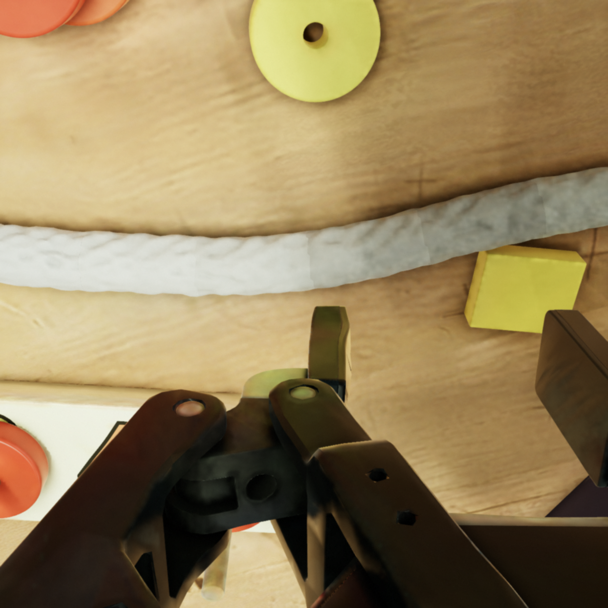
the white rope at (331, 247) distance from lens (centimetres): 22.3
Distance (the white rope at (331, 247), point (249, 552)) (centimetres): 14.2
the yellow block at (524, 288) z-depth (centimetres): 23.2
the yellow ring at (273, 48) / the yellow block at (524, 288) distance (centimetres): 10.7
